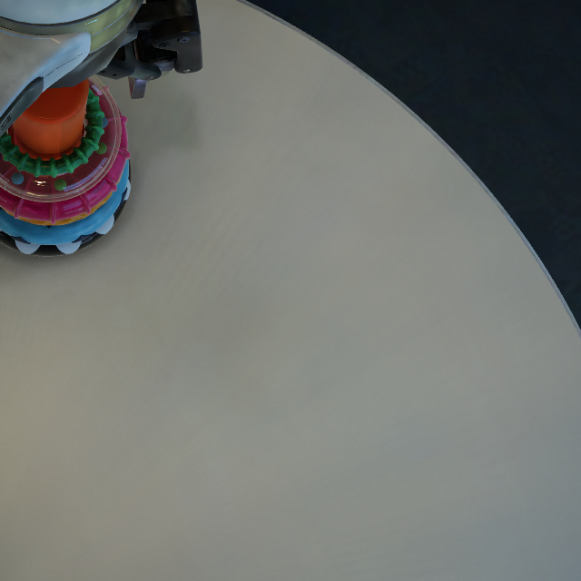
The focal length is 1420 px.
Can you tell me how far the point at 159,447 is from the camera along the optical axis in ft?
2.92

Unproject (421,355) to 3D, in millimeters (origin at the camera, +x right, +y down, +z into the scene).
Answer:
(86, 42, 929)

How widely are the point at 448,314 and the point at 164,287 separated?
0.616ft

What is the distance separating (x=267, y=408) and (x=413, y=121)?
0.713ft

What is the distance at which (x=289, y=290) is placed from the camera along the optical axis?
0.92 metres

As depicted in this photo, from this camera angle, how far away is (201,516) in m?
0.89

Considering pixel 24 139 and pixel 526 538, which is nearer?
pixel 24 139

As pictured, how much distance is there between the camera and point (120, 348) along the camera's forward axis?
0.90 m

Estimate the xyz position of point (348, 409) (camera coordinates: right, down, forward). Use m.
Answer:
(0.037, 0.077, 0.915)

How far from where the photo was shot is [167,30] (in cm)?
65.7

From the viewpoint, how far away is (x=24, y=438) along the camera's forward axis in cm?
87.9

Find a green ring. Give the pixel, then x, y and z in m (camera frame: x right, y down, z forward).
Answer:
(8, 150), at (-0.153, -0.076, 0.772)

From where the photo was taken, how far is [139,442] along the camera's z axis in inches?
35.04

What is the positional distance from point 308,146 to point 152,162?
103 mm

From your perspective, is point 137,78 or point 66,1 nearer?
point 66,1

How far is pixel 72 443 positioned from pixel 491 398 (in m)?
0.27

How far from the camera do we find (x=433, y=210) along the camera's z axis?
0.95 metres

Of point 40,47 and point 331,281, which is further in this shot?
point 331,281
